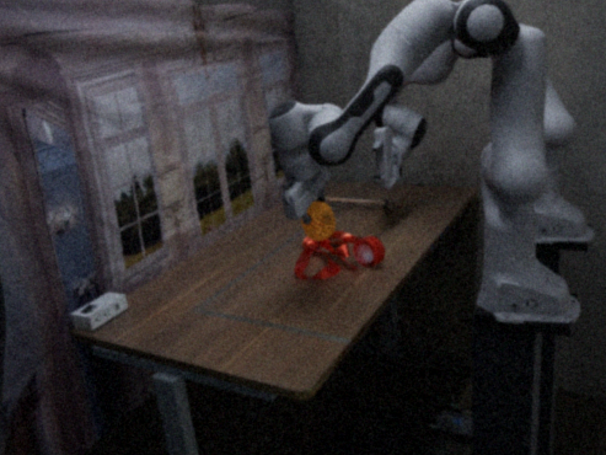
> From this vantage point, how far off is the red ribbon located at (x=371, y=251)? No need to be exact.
1.7 m
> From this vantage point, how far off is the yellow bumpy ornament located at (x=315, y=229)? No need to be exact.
1.5 m
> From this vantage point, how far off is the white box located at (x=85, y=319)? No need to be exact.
1.5 m
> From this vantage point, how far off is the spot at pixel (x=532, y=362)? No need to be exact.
1.4 m
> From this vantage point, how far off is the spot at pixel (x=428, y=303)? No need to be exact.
2.7 m
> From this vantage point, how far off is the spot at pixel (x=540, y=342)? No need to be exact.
1.5 m
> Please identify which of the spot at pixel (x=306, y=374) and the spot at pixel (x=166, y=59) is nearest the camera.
The spot at pixel (x=306, y=374)
